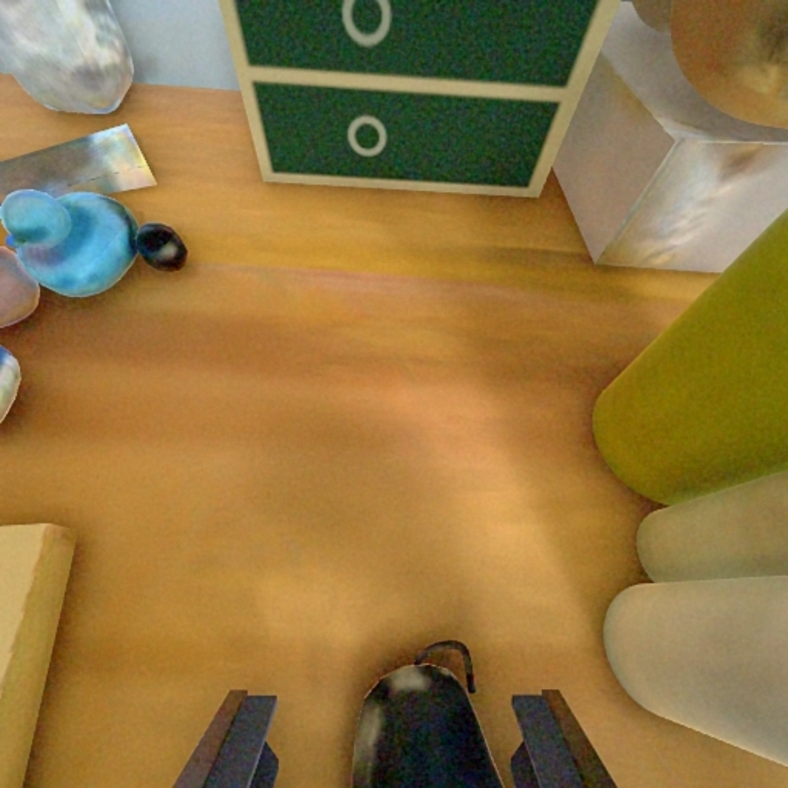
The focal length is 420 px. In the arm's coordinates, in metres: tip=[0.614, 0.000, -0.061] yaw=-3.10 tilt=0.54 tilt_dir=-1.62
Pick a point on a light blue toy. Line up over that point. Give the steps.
Light blue toy: at (42, 230)
Where the gripper would land: (392, 703)
Gap right in the image: about -0.140 m
Gap up in the image: about 0.158 m
Image right, in the arm's axes = (cos(yaw), sin(yaw)) = (cos(-3.10), sin(-3.10)) = (-0.999, -0.042)
Image up, in the arm's axes = (-sin(yaw), cos(yaw)) = (0.042, -0.999)
Move = gap right * image right + gap up * image up = -0.140 * (-0.999, -0.042) + 0.158 * (0.042, -0.999) = (0.146, -0.152) m
New position = tip + move = (0.614, 0.000) + (0.146, -0.152) = (0.760, -0.152) m
Distance to move = sqrt(0.146^2 + (-0.152)^2) = 0.211 m
Lined up before the move (within 0.02 m)? 0.211 >= 0.02, so no
